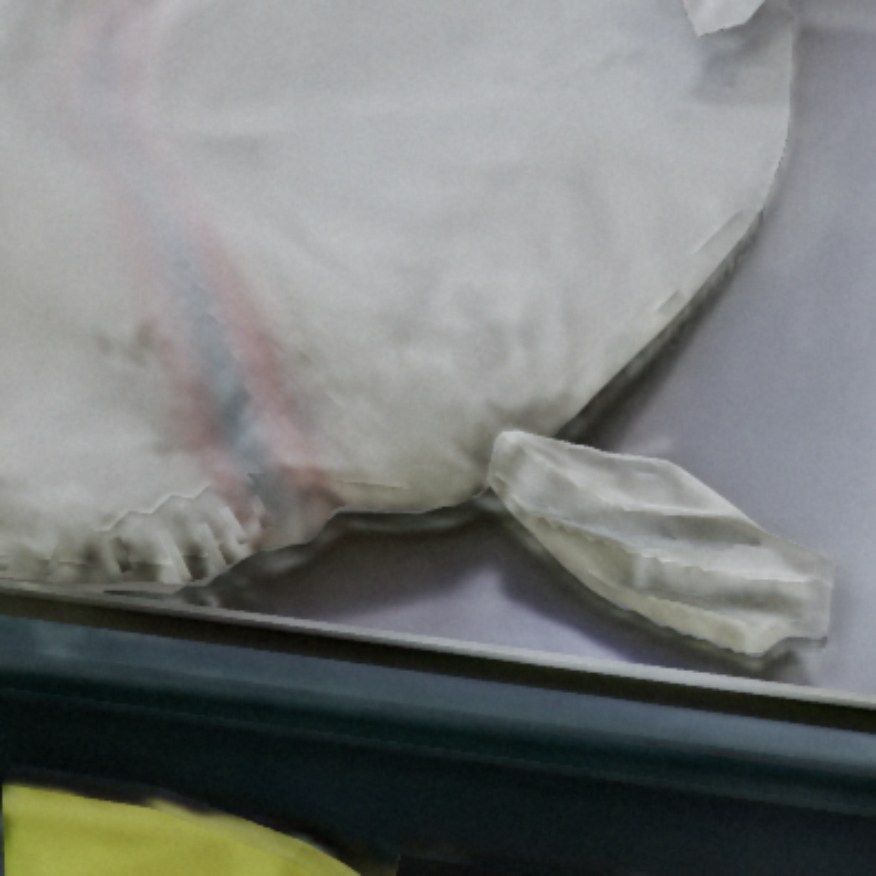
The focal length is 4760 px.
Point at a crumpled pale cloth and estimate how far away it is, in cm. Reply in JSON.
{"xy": [726, 569], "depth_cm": 102.8}
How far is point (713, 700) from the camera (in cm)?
97.3
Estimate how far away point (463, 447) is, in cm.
106.0
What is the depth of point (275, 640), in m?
0.983
